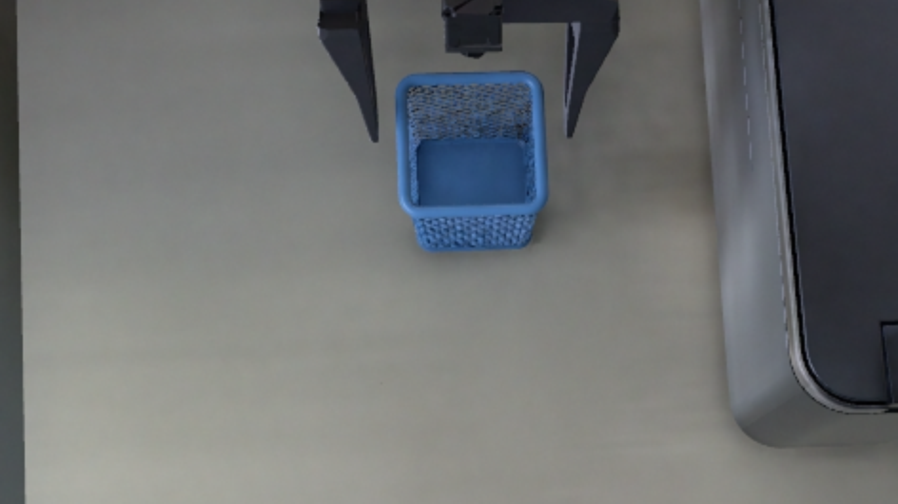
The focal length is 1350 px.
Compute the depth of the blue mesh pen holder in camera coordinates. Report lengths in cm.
70.5 cm

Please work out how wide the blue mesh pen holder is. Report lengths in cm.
7.8 cm

